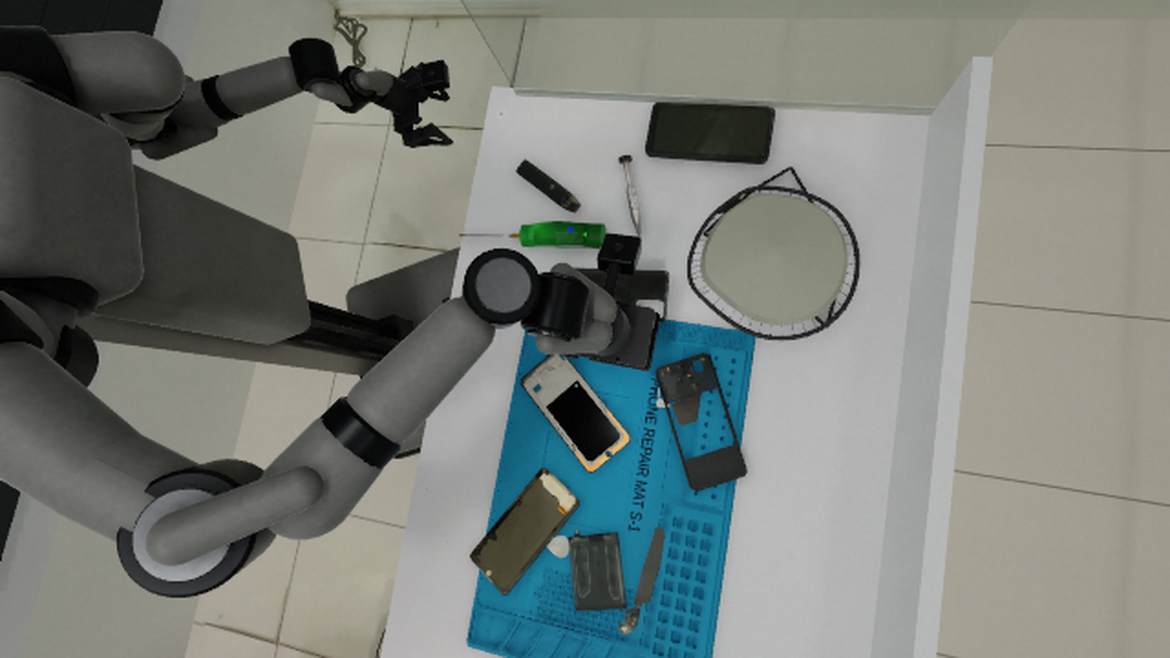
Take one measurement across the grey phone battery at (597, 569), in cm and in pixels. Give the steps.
True span ≈ 6.1 cm
Endpoints: (572, 572), (621, 567)
Apparent span = √((621 - 572)² + (572 - 567)²) = 49 px
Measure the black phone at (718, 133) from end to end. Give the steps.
True span ≈ 16.0 cm
Endpoints: (649, 129), (771, 136)
Apparent span = √((771 - 649)² + (136 - 129)²) = 122 px
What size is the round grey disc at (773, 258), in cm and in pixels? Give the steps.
True span ≈ 19.9 cm
Endpoints: (720, 205), (835, 320)
Apparent span = √((835 - 720)² + (320 - 205)²) = 163 px
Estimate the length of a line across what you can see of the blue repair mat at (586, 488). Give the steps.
True span ≈ 30.1 cm
Endpoints: (497, 476), (733, 508)
Apparent span = √((733 - 497)² + (508 - 476)²) = 238 px
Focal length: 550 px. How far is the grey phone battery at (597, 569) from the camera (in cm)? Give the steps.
Distance = focal length · true span / apparent span = 550 · 6.1 / 49 = 68.5 cm
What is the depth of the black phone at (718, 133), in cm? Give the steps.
Distance = focal length · true span / apparent span = 550 · 16.0 / 122 = 72.1 cm
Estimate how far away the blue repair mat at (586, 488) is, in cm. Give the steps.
Distance = focal length · true span / apparent span = 550 · 30.1 / 238 = 69.6 cm
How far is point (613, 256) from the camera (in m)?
0.593
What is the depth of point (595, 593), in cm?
67.1
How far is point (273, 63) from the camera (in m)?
0.819
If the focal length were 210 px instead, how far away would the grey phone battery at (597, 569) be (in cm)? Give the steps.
Distance = focal length · true span / apparent span = 210 · 6.1 / 49 = 26.1 cm
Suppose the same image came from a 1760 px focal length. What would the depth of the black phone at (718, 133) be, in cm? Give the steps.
Distance = focal length · true span / apparent span = 1760 · 16.0 / 122 = 230.8 cm
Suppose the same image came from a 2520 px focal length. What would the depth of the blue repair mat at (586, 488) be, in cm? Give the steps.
Distance = focal length · true span / apparent span = 2520 · 30.1 / 238 = 318.7 cm
